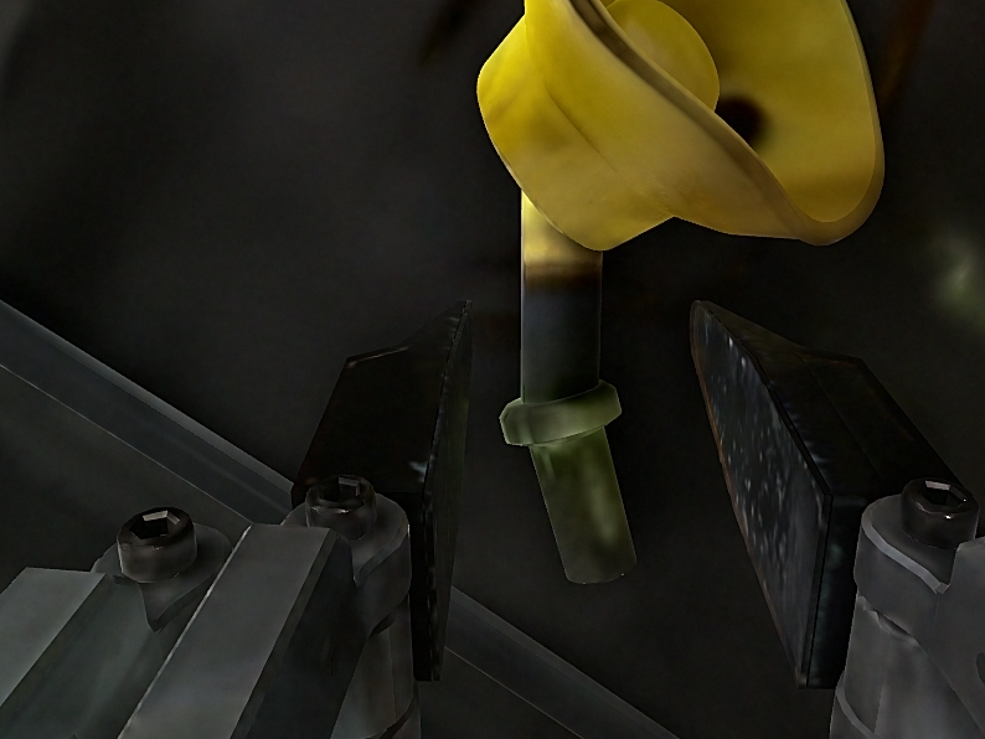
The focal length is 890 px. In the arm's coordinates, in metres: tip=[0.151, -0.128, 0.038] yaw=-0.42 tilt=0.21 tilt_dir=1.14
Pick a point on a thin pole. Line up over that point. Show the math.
Thin pole: pixel (52, 366)
Going straight down, the gripper lands at: (578, 311)
Error right in the image ≈ -0.086 m
Error up in the image ≈ -0.010 m
Image right, in the arm's axes = (cos(yaw), sin(yaw)) = (cos(-0.42), sin(-0.42)) = (0.913, -0.408)
Image up, in the arm's axes = (-sin(yaw), cos(yaw)) = (0.408, 0.913)
Move = error right × image right + error up × image up = -0.086 × (0.913, -0.408) + (-0.010) × (0.408, 0.913) = (-0.083, 0.026) m
Goal = tip + move = (0.151, -0.128) + (-0.083, 0.026) = (0.068, -0.102) m
Length of the move = √((-0.083)² + 0.026²) = 0.087 m
Lined up to begin with (within 0.02 m)? 0.087 ≥ 0.02, so no
